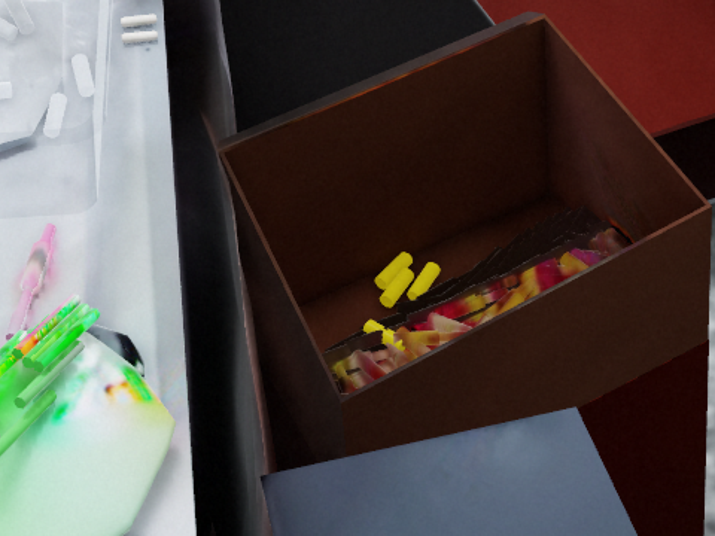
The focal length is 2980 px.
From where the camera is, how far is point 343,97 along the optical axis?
9.289 feet

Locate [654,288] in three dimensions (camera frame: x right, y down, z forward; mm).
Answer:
(281, 19, 2812)

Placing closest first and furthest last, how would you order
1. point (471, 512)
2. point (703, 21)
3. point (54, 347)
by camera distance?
1. point (54, 347)
2. point (471, 512)
3. point (703, 21)

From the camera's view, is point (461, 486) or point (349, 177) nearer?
point (461, 486)

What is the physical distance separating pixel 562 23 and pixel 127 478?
1267 millimetres

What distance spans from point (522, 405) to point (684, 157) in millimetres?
734

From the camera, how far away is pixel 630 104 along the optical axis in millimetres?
3331

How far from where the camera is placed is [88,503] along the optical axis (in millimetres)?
2307

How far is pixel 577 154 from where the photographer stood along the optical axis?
9.739ft

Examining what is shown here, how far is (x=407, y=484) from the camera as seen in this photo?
2563 mm

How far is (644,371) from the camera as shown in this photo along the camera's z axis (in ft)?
9.475

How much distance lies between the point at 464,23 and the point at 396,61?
92 mm

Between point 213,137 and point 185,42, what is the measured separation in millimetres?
106

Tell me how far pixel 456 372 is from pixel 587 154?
0.335 meters

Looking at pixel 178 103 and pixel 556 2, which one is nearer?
pixel 178 103

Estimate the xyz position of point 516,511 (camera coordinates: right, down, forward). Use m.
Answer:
(0.135, 0.207, 2.534)

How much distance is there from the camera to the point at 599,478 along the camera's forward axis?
255.3 cm

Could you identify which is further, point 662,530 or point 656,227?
point 662,530

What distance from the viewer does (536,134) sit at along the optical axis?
9.836 ft

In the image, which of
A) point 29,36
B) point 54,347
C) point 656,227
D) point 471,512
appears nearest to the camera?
point 54,347

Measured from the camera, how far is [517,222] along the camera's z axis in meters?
3.040

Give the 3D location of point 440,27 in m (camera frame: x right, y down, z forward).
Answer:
(0.088, -0.256, 3.169)

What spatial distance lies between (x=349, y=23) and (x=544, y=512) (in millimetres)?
822
